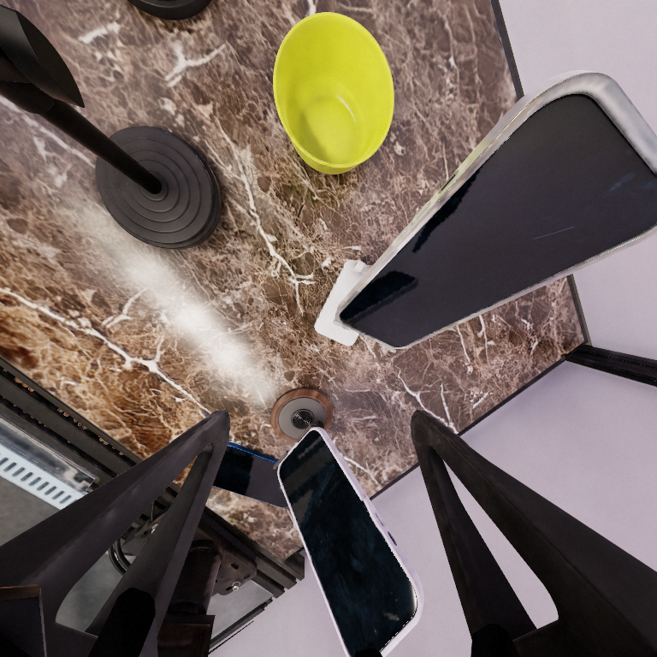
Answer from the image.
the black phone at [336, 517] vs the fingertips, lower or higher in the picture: lower
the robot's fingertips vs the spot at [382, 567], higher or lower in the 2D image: higher
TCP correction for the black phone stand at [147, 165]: 17.4 centimeters left; 14.4 centimeters up
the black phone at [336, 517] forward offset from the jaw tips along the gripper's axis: 1.5 centimeters
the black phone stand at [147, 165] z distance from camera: 19.2 centimeters
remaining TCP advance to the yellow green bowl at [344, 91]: 23.7 centimeters
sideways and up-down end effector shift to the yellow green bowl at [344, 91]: 2.3 centimeters right; 22.3 centimeters up
